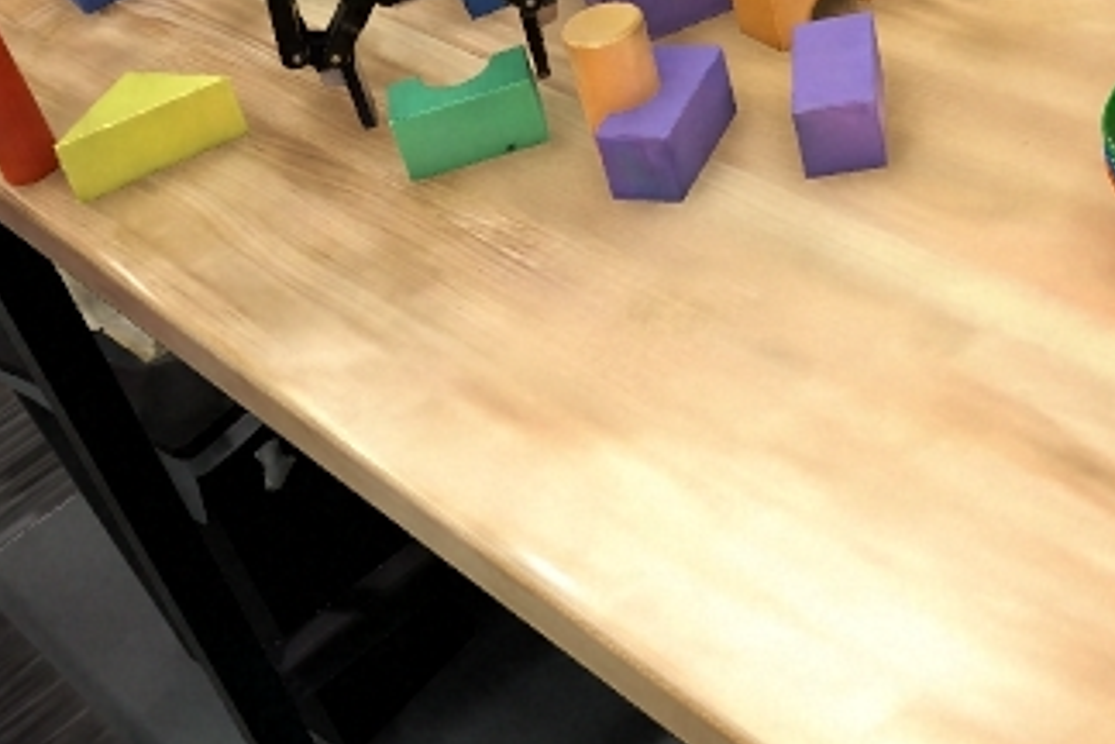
**Is the orange cylindrical block at x=628, y=80's width bigger than 0.018 m?**
Yes.

**From this photo, how wide is the yellow triangular block at x=118, y=146 (m)?**
About 0.061 m.

**Compute the depth of the purple notched block at x=665, y=132 in camera coordinates. Use m.**
About 0.892 m.

**What's the physical length of the yellow triangular block at x=118, y=146 (m)?**
About 0.103 m.

**Report the depth value at the orange cylindrical block at x=628, y=80. Use m.**
About 0.907 m.

